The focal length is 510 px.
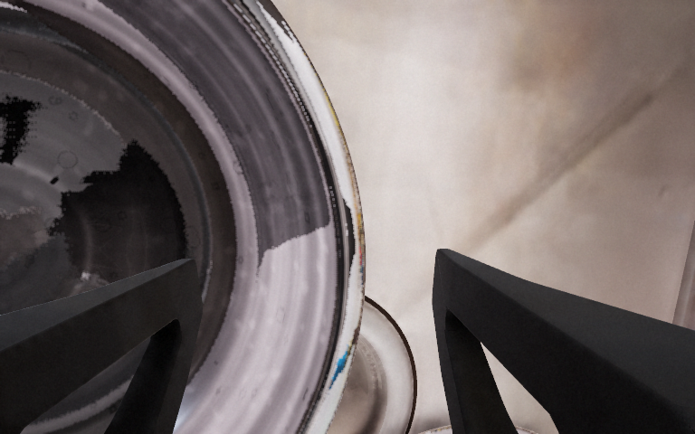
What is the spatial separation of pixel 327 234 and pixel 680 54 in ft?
0.708

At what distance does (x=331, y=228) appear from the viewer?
13.3cm

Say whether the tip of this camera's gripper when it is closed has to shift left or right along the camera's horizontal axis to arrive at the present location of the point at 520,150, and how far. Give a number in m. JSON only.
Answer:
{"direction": "right", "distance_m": 0.085}

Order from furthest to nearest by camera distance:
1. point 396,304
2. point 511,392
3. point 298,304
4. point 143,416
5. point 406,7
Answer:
1. point 511,392
2. point 396,304
3. point 406,7
4. point 298,304
5. point 143,416

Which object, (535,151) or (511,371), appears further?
(535,151)

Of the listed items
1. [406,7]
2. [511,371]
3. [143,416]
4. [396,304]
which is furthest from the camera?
[396,304]

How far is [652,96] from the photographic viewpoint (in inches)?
9.61

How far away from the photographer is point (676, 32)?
0.241 meters

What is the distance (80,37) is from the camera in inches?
5.97

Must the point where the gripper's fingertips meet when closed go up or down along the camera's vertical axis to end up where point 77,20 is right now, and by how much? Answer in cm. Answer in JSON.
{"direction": "up", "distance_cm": 7.2}

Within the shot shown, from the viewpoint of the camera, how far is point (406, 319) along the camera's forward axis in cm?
22.6

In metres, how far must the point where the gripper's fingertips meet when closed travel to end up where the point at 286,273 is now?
0.049

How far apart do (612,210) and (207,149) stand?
19.5cm

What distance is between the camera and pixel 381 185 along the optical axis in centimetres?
20.9

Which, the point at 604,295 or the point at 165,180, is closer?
the point at 165,180

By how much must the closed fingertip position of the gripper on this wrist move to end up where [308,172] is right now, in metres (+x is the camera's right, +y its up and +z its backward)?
(-0.003, 0.026, -0.024)

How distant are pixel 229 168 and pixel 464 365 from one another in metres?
0.106

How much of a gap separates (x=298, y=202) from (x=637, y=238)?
19.4cm

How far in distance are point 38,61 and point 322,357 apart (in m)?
0.123

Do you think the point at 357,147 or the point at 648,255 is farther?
the point at 648,255

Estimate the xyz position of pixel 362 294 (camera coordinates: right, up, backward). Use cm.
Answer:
(0.4, -2.1, -13.7)

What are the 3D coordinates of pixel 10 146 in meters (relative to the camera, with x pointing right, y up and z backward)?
(-0.103, 0.022, -0.155)

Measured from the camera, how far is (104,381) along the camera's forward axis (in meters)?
0.174

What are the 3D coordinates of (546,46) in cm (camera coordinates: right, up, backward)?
(8.6, 7.4, -21.9)

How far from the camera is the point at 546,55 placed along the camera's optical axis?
220mm

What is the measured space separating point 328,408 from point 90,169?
0.349 ft

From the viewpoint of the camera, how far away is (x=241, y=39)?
12.4 cm
